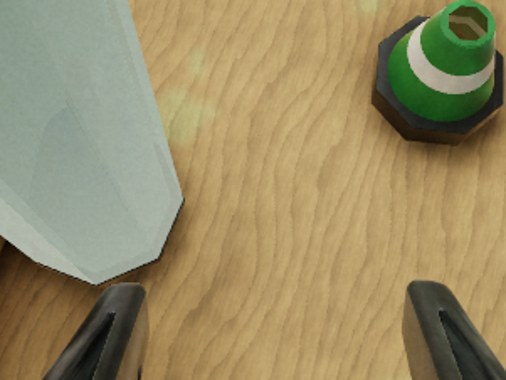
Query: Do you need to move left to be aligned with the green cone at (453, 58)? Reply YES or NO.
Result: NO.
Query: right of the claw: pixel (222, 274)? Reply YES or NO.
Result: NO.
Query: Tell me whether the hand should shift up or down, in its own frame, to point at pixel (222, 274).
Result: Down.
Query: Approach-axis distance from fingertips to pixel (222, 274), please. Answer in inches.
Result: 2.8 inches.
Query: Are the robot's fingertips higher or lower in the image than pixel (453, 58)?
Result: Lower.
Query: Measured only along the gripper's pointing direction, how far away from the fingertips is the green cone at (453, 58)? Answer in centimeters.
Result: 8.5 centimeters.
